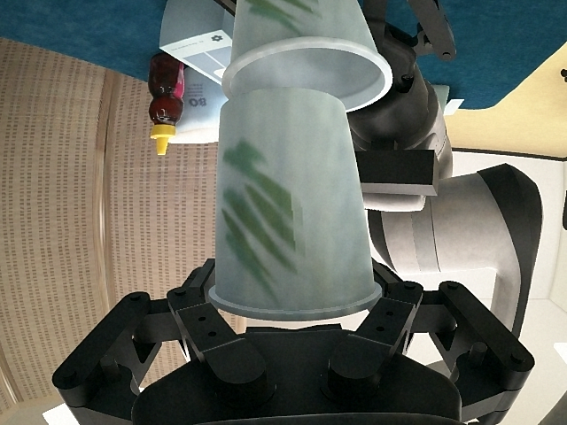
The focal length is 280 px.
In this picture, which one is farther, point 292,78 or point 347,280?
point 292,78

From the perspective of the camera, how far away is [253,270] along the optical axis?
0.091 meters

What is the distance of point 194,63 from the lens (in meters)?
0.281

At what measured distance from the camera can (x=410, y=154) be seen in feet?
0.582

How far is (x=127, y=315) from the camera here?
0.285 ft

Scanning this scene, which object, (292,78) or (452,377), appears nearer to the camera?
(452,377)

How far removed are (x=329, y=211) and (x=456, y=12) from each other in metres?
0.313

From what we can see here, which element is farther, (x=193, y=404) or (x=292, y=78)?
(x=292, y=78)

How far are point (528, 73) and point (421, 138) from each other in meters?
0.351

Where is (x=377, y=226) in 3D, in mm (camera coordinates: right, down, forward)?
(92, 13, 267)

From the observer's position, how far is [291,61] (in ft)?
0.478

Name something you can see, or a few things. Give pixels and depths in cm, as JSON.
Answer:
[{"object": "brown syrup bottle", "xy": [168, 93], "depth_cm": 37.3}, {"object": "white cup", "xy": [322, 257], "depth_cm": 8.9}]

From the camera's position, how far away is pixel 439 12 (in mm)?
103

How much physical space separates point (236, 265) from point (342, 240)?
0.037m

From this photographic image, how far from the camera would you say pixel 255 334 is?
0.270 ft

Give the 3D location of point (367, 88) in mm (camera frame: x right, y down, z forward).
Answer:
(42, -62, 129)

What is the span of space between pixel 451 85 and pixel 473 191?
0.346 metres

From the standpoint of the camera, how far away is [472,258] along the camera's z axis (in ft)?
0.700
